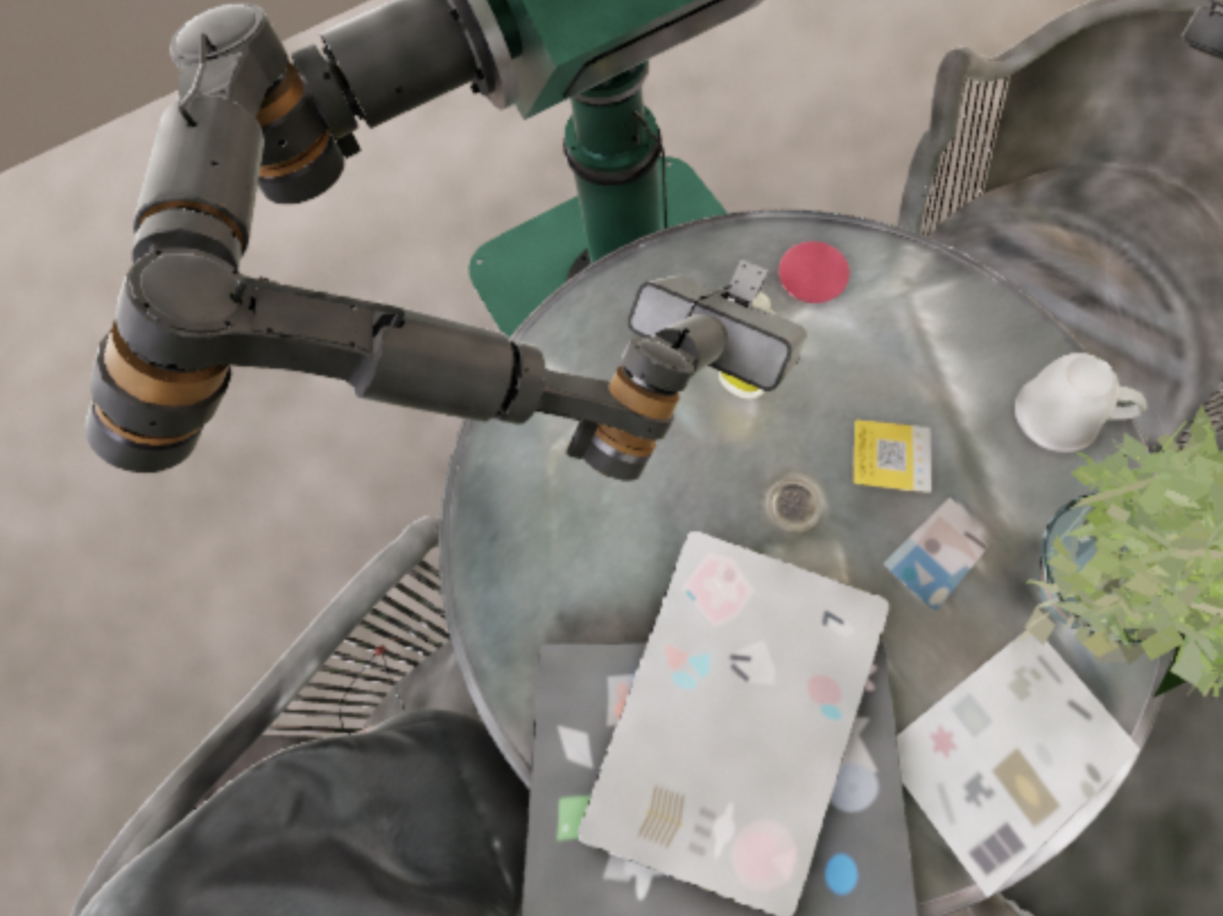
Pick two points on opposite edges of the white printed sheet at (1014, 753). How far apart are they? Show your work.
Real size ≈ 20.6 cm
Edge pixels: (933, 824), (1089, 690)
Apparent size = √((1089 − 933)² + (824 − 690)²) = 206 px
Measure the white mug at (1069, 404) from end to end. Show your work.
Real size ≈ 11.8 cm
Edge pixels: (1024, 431), (1116, 377)
Apparent size = √((1116 − 1024)² + (431 − 377)²) = 107 px
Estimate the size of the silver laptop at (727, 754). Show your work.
Real size ≈ 30.8 cm
Edge pixels: (682, 881), (797, 565)
Apparent size = √((797 − 682)² + (881 − 565)²) = 336 px
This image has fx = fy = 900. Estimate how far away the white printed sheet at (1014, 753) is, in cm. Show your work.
Depth = focal length × real size ÷ apparent size = 900 × 20.6 ÷ 206 = 90.0 cm
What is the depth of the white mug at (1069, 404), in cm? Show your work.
Depth = focal length × real size ÷ apparent size = 900 × 11.8 ÷ 107 = 99.3 cm
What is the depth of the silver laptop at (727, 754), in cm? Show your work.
Depth = focal length × real size ÷ apparent size = 900 × 30.8 ÷ 336 = 82.5 cm
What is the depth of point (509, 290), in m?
1.725
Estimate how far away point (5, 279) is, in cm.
211.1
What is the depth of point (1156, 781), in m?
1.111
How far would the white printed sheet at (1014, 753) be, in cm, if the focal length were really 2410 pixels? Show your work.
Depth = focal length × real size ÷ apparent size = 2410 × 20.6 ÷ 206 = 241.0 cm
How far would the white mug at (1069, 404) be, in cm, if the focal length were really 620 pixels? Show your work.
Depth = focal length × real size ÷ apparent size = 620 × 11.8 ÷ 107 = 68.4 cm
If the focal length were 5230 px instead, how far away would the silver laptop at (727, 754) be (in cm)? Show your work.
Depth = focal length × real size ÷ apparent size = 5230 × 30.8 ÷ 336 = 479.4 cm
